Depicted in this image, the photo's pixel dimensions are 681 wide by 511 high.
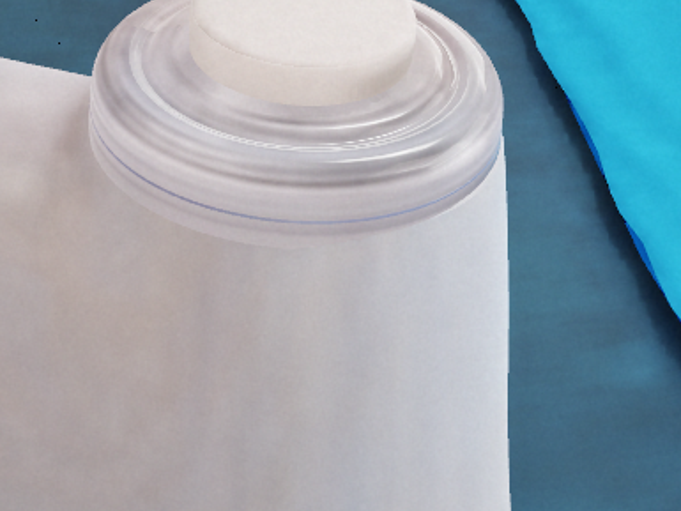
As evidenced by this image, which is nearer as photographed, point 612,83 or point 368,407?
point 368,407

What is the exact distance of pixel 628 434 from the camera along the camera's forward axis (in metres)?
0.399

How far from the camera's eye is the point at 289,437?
29.6 centimetres

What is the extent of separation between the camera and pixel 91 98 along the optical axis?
0.297 m

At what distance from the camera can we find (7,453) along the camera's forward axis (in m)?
0.315

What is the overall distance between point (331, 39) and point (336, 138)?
0.046 ft

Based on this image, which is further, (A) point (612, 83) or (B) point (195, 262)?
(A) point (612, 83)

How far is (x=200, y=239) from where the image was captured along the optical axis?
28.5cm

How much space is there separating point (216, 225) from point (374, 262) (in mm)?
21

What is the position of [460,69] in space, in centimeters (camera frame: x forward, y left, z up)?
(30.0, -1.6, 2.5)

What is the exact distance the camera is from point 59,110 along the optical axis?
309mm

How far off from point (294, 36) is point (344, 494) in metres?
0.062

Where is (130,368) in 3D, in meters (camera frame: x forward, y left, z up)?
(0.300, 0.028, -0.015)

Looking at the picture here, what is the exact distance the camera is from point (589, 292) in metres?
0.434

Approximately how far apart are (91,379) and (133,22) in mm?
49

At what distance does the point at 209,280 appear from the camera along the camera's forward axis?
11.29 inches

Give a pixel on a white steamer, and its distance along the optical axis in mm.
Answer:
(296, 474), 299 mm
